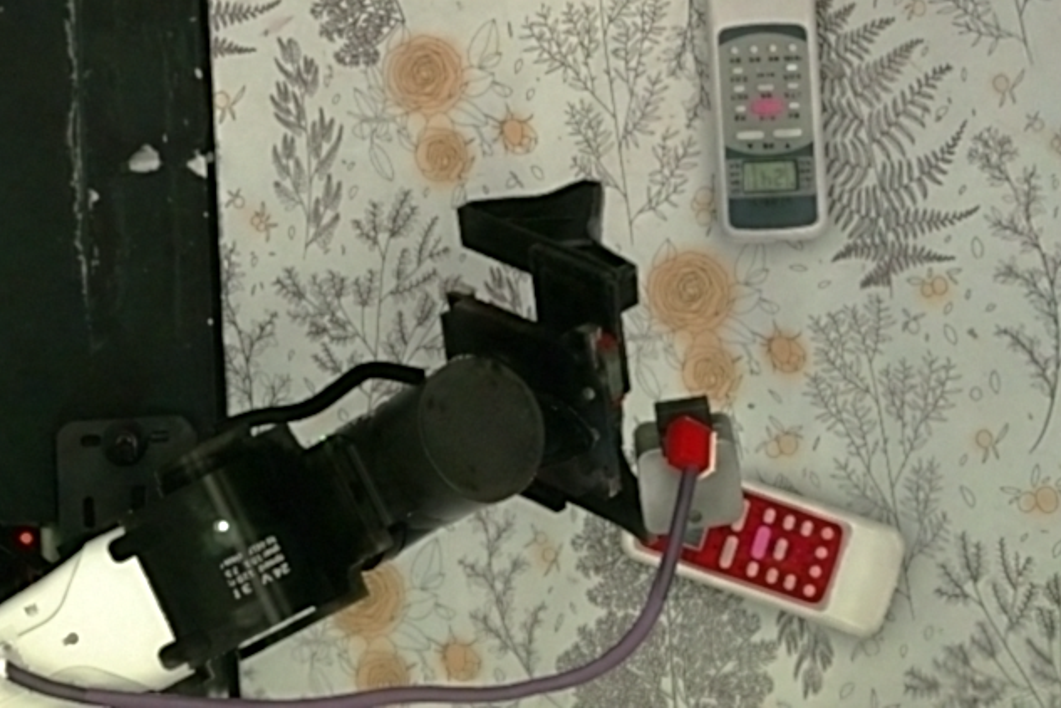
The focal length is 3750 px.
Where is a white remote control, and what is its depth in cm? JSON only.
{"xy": [788, 190], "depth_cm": 186.5}
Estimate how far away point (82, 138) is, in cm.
189.5
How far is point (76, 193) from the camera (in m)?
1.890
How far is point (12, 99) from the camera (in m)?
1.898
